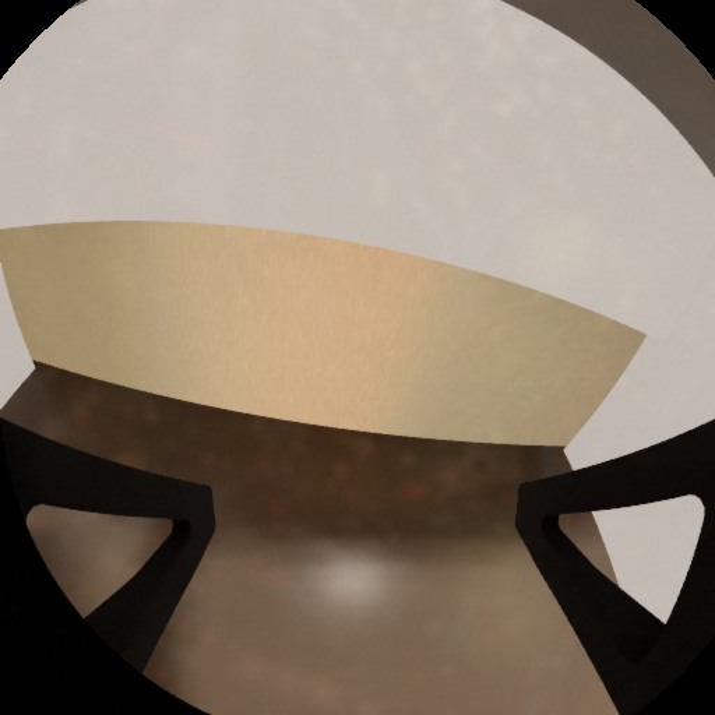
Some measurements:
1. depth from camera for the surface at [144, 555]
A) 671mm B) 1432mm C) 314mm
C
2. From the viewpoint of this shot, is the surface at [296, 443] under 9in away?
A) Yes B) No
B
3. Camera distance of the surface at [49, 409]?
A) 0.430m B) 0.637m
A
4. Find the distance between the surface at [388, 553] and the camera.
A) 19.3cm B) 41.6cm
B
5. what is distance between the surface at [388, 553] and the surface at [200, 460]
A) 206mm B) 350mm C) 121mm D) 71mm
B
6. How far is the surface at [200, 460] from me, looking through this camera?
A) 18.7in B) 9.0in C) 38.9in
A
